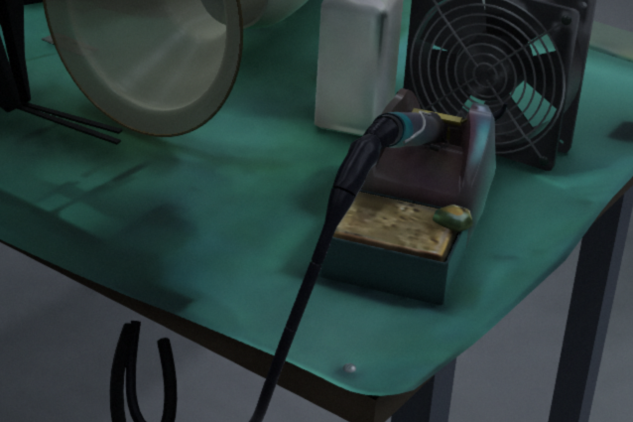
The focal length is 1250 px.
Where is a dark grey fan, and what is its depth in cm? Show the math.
Pixel: (507, 61)
Opposite edges: (407, 42), (582, 85)
Apparent span = sqrt((582 - 407)^2 + (85 - 42)^2) = 180 px
Actual span: about 12.9 cm
Distance from the camera = focal length * actual span / apparent span = 1250 * 12.9 / 180 = 89.6 cm
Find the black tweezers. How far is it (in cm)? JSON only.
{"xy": [36, 109], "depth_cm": 89.6}
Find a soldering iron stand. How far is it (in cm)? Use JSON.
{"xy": [468, 165], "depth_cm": 78.6}
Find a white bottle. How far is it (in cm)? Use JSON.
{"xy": [342, 102], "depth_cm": 91.5}
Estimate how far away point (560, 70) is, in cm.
87.8
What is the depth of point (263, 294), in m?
0.745
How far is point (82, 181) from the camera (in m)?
0.846
